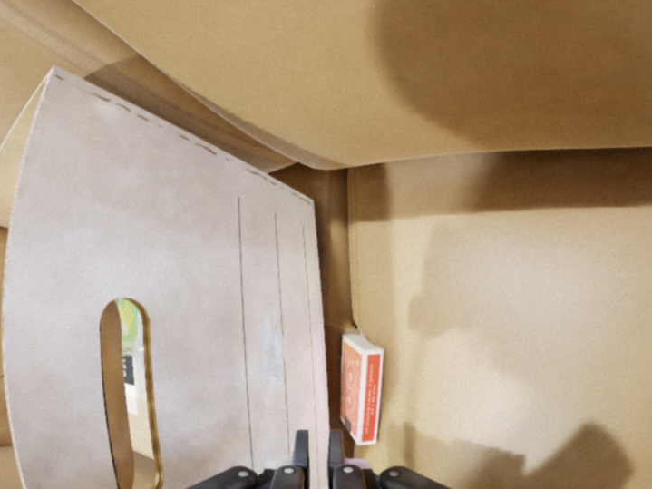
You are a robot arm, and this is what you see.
Compared with the jaws, the spot at pixel (218, 135) is off to the left.
Centering the tool tip on the spot at pixel (204, 266) calls for a sideways translation of 67 millimeters to the left.
Measured against the claw, the spot at pixel (507, 451) lies right.
Along the tool axis, the spot at pixel (204, 266) sits beyond the tool tip by 24 millimeters.
To point right at the spot at pixel (204, 266), the image-frame shift for the gripper is up.
